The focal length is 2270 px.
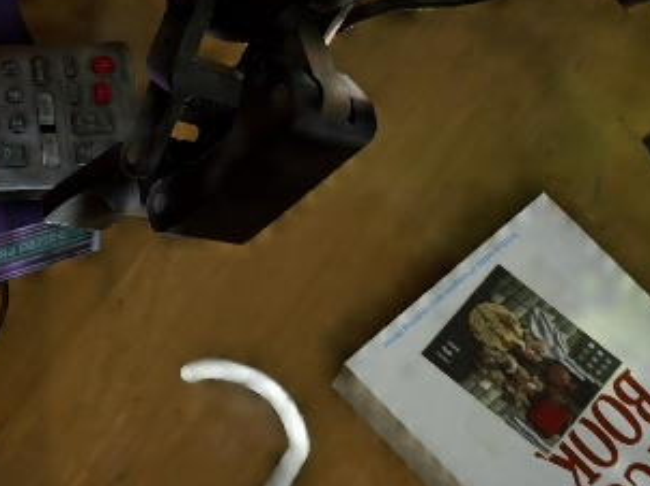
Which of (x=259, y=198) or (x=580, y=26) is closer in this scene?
(x=259, y=198)

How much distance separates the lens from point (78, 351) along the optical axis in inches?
30.69

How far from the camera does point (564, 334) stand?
31.40 inches

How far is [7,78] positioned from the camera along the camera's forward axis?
2.338 feet

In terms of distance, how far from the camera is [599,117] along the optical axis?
858mm

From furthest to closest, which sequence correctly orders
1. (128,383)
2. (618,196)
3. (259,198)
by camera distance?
(618,196), (128,383), (259,198)

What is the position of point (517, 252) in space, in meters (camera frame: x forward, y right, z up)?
(0.808, 0.068, -0.003)

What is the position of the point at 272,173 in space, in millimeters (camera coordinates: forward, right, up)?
(549, -13, 17)

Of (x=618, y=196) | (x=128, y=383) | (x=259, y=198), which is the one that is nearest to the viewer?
(x=259, y=198)

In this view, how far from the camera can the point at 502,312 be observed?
0.796m

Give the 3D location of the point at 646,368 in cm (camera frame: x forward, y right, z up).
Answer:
(79.8, 11.3, -4.4)

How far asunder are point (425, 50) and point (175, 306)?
14.5 centimetres

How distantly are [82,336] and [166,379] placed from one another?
0.033m

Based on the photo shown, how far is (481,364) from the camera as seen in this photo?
0.786 meters

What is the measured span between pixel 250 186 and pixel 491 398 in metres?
0.251

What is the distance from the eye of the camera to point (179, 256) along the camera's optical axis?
80.1cm

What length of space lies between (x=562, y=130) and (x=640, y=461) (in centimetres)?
13.8

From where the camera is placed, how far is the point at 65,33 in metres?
0.830

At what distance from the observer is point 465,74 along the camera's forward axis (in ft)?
2.805

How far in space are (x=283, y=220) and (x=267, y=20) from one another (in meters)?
0.271

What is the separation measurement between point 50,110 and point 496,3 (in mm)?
227

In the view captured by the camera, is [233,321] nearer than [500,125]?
Yes

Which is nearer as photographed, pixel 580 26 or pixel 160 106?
pixel 160 106
